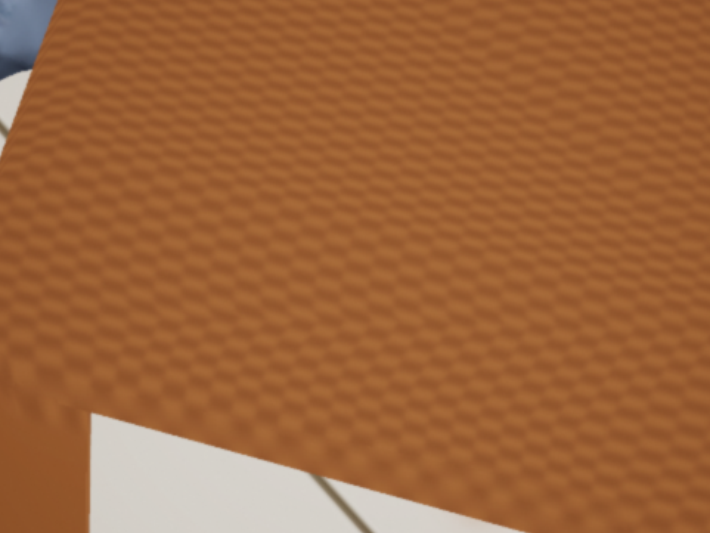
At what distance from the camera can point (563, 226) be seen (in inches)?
30.20

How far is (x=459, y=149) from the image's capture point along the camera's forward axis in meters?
0.777

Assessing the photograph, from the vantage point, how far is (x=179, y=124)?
0.779 m

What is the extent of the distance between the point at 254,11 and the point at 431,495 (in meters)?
0.177

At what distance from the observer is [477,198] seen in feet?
2.528

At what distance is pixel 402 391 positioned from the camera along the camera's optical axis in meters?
0.748

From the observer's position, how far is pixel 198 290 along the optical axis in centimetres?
75.9

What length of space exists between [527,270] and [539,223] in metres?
0.017

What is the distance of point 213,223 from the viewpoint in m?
0.767

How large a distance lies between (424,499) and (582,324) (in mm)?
81

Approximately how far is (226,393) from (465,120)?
0.123 meters

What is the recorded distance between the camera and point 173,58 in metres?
0.788

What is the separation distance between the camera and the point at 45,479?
2.861 ft

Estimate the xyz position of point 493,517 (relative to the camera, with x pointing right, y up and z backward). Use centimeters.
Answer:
(4.7, -8.4, -77.2)

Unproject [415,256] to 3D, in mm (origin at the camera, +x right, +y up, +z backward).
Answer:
(20, 3, -763)

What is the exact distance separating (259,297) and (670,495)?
5.85 inches

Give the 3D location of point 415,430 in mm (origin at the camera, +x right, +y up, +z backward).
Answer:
(20, -53, -748)

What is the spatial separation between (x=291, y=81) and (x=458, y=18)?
0.062 m
